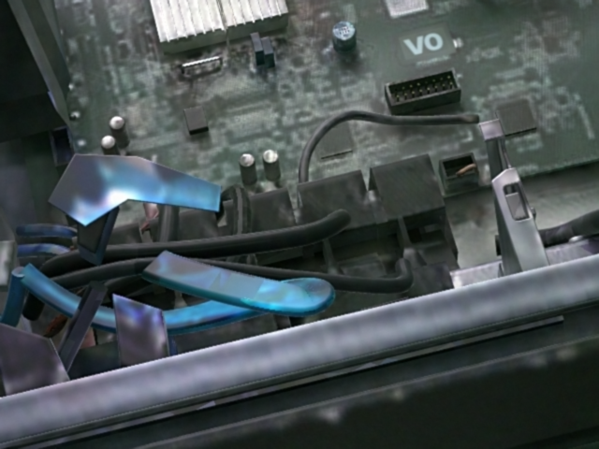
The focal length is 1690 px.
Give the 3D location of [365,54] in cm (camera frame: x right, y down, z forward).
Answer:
(2.2, -5.6, 55.7)

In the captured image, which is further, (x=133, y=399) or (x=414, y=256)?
(x=414, y=256)

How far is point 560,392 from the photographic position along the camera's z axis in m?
0.34

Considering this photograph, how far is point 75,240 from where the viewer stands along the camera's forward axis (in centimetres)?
44.4

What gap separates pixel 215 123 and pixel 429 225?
10.6 centimetres

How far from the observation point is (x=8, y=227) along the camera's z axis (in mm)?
530

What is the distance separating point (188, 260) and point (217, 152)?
0.15m

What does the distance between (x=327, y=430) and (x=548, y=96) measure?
0.24m

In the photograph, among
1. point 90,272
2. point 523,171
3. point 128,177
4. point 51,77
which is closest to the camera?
point 128,177

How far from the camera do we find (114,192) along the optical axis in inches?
14.90

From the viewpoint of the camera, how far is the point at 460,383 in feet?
1.12

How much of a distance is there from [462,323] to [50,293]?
115mm

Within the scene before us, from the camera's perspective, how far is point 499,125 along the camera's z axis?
14.95 inches

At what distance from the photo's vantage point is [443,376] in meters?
0.34

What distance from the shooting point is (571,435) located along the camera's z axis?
1.098ft

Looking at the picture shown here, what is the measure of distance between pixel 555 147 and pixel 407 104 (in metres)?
0.05

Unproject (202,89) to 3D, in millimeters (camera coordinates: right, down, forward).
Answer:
(-32, -44, 554)

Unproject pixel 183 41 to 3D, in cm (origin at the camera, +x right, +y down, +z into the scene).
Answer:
(-3.8, -6.0, 55.5)

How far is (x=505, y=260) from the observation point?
0.41 m

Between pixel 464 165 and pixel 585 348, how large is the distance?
195 millimetres

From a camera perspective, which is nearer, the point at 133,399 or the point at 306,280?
the point at 133,399

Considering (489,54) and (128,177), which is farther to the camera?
(489,54)

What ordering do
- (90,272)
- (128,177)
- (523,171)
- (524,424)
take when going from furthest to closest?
1. (523,171)
2. (90,272)
3. (128,177)
4. (524,424)
